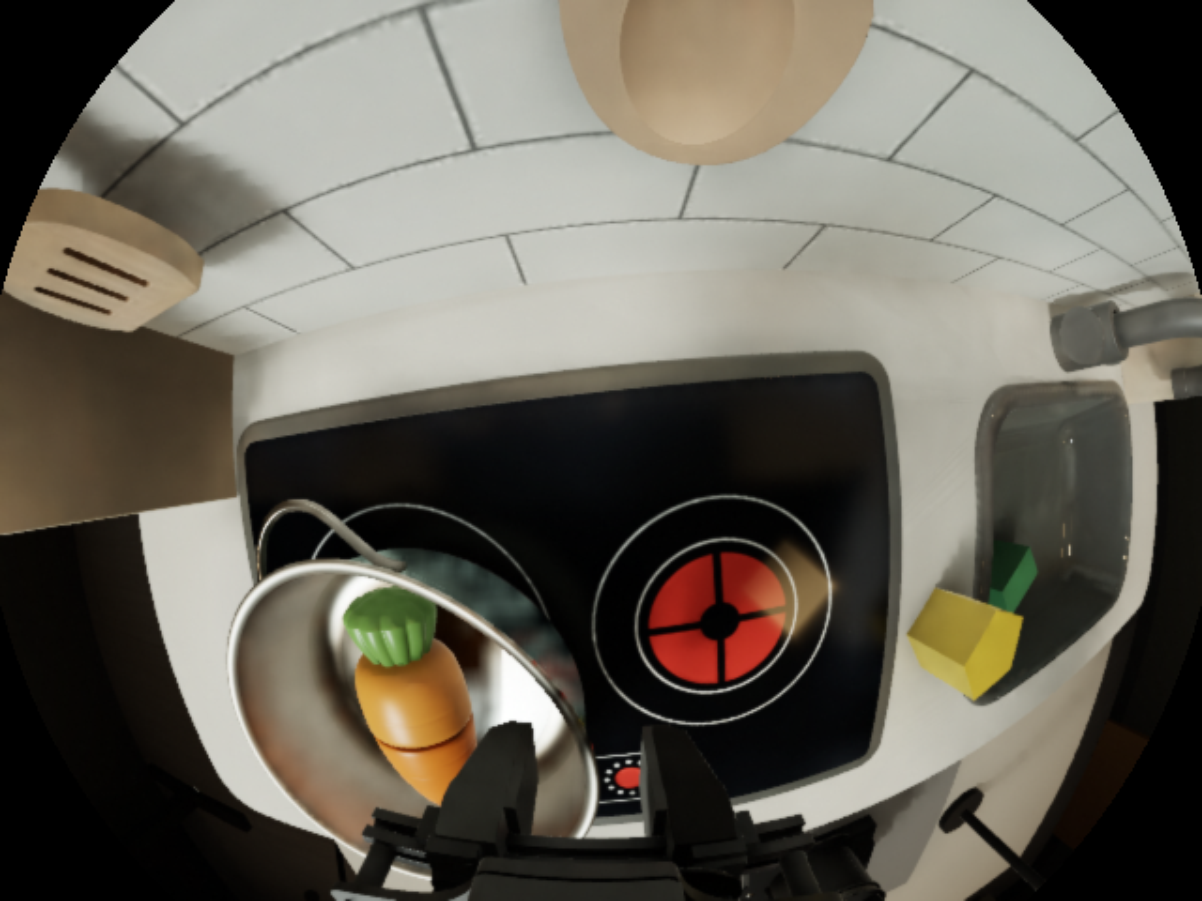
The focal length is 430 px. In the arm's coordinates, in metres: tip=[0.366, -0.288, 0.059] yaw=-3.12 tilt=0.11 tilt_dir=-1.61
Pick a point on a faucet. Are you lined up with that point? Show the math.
Faucet: pixel (1071, 338)
Spot straight below the gripper: (590, 689)
Gap right in the picture ≈ 0.269 m
Gap up in the picture ≈ 0.150 m
Picture right, in the arm's axes = (cos(yaw), sin(yaw)) = (cos(-3.12), sin(-3.12)) = (-1.000, -0.022)
Picture up, in the arm's axes = (-sin(yaw), cos(yaw)) = (0.022, -1.000)
Move = gap right × picture right + gap up × picture up = 0.269 × (-1.000, -0.022) + 0.150 × (0.022, -1.000) = (-0.266, -0.156) m
Goal = tip + move = (0.366, -0.288) + (-0.266, -0.156) = (0.100, -0.444) m
Length of the move = √((-0.266)² + (-0.156)²) = 0.308 m
Lined up (within 0.02 m)? 0.308 ≥ 0.02, so no
